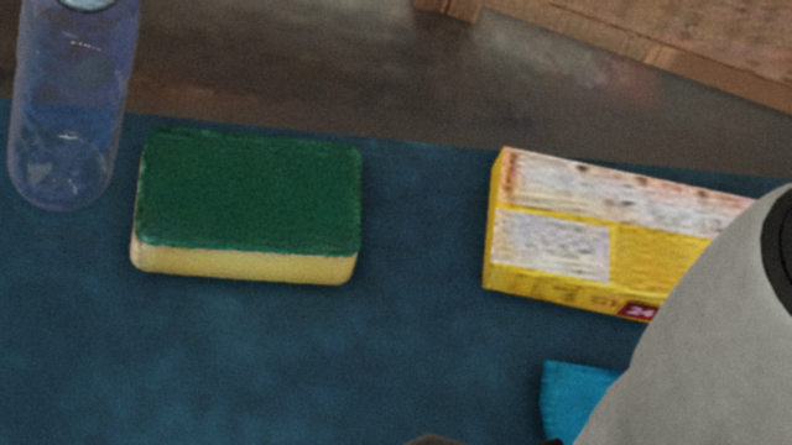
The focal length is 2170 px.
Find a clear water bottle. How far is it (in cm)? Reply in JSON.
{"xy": [61, 147], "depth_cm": 99.9}
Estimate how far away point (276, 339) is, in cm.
104.2
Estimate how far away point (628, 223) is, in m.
1.092
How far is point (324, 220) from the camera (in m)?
1.047
